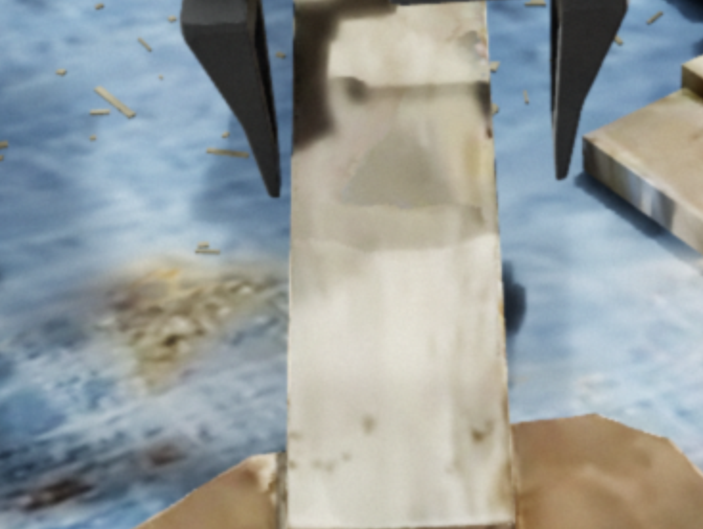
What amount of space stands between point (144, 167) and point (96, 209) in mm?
28

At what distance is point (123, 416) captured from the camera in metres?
0.93

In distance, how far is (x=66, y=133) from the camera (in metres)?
1.06

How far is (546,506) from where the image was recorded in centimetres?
84.2

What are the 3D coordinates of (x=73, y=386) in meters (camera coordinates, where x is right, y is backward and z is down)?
(-0.088, -0.944, 0.038)

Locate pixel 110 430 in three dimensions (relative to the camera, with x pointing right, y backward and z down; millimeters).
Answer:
(-75, -926, 51)

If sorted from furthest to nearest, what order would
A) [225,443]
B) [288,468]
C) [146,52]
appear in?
[146,52], [225,443], [288,468]

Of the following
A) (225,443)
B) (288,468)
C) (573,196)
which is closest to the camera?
(288,468)

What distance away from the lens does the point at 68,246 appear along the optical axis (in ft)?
3.29

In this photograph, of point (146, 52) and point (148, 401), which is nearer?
point (148, 401)

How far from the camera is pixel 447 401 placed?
2.816 feet

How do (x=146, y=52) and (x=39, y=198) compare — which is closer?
(x=39, y=198)

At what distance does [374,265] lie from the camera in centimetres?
90.0

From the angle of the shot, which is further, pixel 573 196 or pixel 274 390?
pixel 573 196

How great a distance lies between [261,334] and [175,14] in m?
0.20

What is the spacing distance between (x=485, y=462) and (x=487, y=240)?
9.0 centimetres

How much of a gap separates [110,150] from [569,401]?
0.21 metres

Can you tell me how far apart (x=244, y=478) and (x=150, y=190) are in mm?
195

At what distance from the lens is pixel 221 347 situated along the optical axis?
0.95 meters

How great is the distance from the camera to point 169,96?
1072 millimetres

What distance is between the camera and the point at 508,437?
84.7 cm

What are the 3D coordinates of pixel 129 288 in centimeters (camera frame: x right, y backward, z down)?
(-7.3, -98.3, 0.8)

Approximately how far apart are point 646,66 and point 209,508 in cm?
29.8
